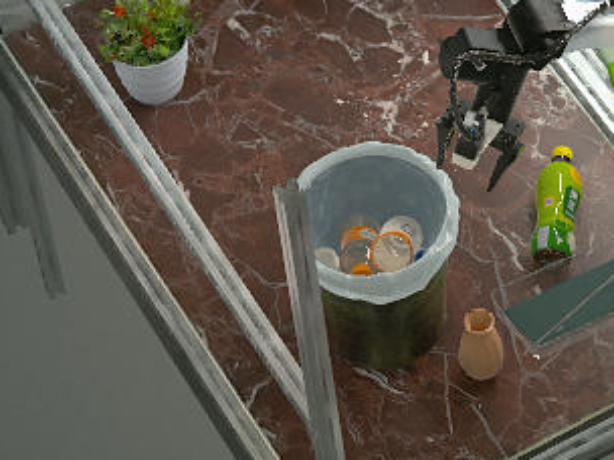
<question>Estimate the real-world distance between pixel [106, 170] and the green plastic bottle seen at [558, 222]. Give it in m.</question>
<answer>0.72</answer>
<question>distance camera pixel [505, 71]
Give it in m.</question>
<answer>4.54</answer>
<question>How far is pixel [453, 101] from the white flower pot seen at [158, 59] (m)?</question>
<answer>0.81</answer>
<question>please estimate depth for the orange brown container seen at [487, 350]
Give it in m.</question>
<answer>4.75</answer>
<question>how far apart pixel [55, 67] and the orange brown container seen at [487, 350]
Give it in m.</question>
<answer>0.92</answer>
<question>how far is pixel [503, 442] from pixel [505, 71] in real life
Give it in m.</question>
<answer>0.57</answer>
